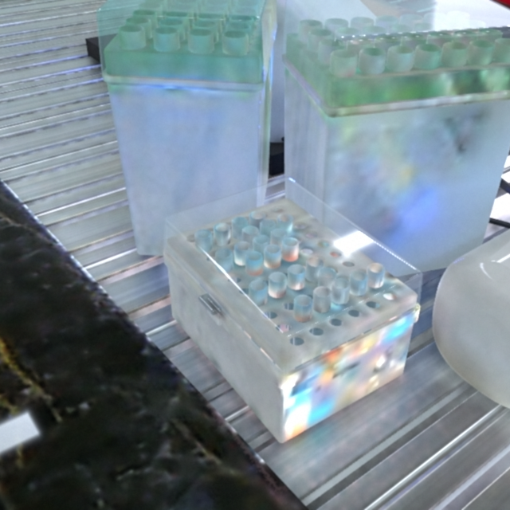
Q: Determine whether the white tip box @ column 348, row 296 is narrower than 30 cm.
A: Yep.
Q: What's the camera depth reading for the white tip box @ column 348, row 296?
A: 29 cm.
